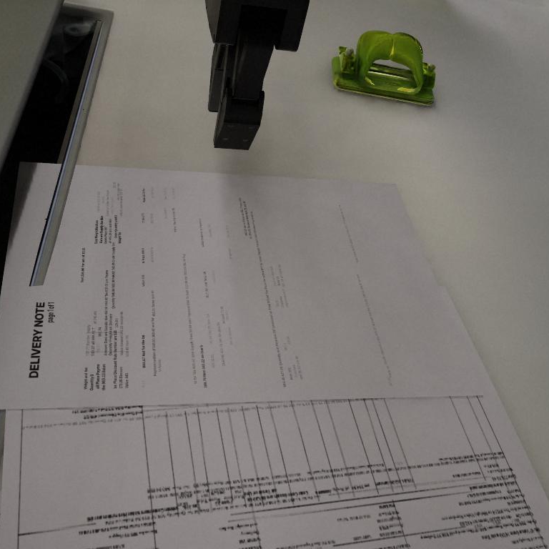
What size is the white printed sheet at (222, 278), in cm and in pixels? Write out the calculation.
Real size: about 29.6 cm
Edge pixels: (2, 285), (432, 273)
Size in pixels = sqrt((432 - 2)^2 + (285 - 273)^2) = 430 px
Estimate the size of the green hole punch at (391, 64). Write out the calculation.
Real size: about 9.5 cm
Edge pixels: (339, 55), (435, 72)
Size in pixels = sqrt((435 - 339)^2 + (72 - 55)^2) = 97 px
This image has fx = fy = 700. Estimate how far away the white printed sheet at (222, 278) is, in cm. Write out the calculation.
Depth = focal length * real size / size in pixels = 700 * 29.6 / 430 = 48.2 cm
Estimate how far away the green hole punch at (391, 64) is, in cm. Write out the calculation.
Depth = focal length * real size / size in pixels = 700 * 9.5 / 97 = 68.6 cm
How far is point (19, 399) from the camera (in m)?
0.38
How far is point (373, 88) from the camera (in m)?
0.67
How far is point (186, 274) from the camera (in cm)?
46.6
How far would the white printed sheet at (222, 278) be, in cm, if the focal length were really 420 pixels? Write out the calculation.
Depth = focal length * real size / size in pixels = 420 * 29.6 / 430 = 28.9 cm
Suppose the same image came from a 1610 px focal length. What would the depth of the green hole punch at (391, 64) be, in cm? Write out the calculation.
Depth = focal length * real size / size in pixels = 1610 * 9.5 / 97 = 157.7 cm
